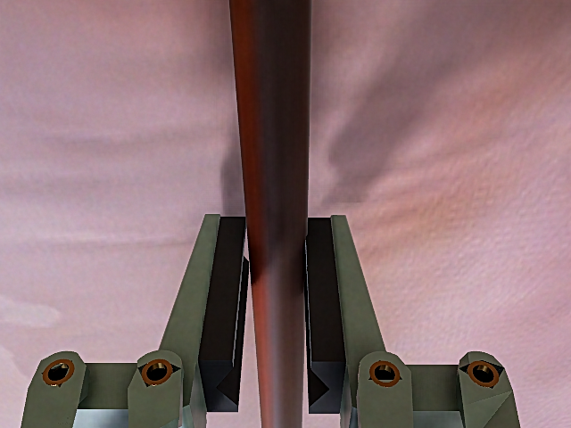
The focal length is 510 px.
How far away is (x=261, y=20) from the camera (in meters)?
0.097

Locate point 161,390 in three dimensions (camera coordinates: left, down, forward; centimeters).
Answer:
(2.4, 3.4, 9.7)

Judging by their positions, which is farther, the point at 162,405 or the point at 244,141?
the point at 244,141

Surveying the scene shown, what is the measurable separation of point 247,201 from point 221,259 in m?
0.017

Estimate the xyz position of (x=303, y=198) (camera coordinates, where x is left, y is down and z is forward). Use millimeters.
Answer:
(-5, -4, 130)

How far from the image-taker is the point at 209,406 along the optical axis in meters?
0.121

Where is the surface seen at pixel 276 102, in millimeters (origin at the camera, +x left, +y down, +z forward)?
(2, -24, 109)

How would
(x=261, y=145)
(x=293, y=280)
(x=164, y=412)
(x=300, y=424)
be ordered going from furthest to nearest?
1. (x=300, y=424)
2. (x=293, y=280)
3. (x=261, y=145)
4. (x=164, y=412)

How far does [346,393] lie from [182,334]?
0.126 ft

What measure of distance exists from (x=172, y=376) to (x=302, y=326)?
0.071 m

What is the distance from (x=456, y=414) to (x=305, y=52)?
79 mm

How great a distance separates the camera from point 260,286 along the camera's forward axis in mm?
147

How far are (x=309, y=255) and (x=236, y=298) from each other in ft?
0.078

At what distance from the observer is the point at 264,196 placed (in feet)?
0.409

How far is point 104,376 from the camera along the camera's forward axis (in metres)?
0.105

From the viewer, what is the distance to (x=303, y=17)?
10.0 cm

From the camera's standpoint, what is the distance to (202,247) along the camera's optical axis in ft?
0.446

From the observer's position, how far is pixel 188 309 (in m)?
0.119

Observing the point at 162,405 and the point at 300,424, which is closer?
the point at 162,405

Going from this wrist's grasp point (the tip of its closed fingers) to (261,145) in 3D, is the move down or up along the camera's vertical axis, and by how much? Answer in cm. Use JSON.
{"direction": "up", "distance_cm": 2.6}

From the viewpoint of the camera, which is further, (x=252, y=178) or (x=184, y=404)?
(x=252, y=178)

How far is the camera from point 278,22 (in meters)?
0.098

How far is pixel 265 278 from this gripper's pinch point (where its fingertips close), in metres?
0.012

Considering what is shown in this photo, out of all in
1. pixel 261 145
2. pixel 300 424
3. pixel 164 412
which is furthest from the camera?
pixel 300 424

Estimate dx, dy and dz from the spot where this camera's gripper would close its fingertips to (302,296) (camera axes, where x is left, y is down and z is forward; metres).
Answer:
(-0.008, 0.015, 0.001)

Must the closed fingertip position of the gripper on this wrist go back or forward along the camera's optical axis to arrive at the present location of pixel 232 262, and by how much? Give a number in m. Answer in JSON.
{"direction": "back", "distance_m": 0.020}
